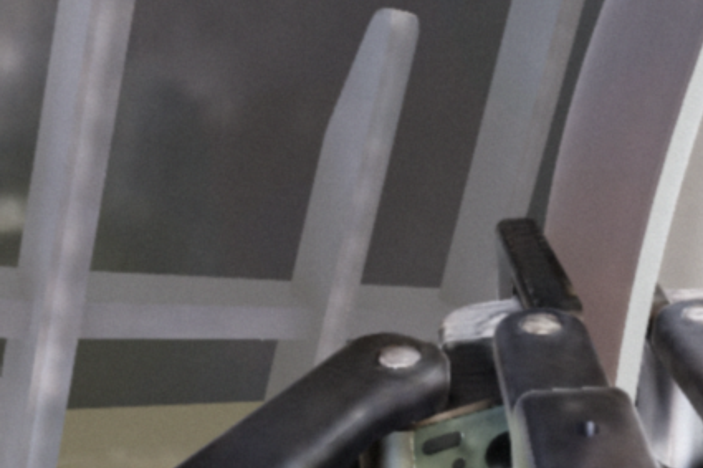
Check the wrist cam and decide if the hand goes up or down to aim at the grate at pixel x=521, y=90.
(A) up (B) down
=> (A)
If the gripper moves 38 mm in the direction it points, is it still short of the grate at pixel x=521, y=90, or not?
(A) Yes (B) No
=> (A)
